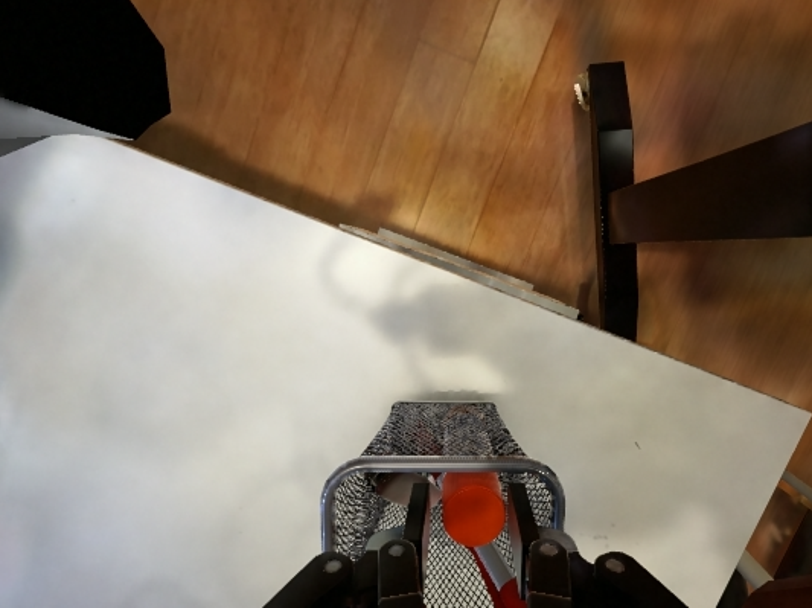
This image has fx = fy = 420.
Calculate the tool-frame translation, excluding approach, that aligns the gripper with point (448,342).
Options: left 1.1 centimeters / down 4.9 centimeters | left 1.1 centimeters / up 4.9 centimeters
left 1.1 centimeters / up 4.9 centimeters
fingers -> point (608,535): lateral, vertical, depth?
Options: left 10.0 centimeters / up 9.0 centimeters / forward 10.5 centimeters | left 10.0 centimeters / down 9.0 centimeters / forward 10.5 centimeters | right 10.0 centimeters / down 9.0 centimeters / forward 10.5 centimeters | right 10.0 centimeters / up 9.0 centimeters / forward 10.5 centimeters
right 10.0 centimeters / down 9.0 centimeters / forward 10.5 centimeters
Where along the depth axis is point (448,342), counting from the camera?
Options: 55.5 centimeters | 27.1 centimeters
27.1 centimeters
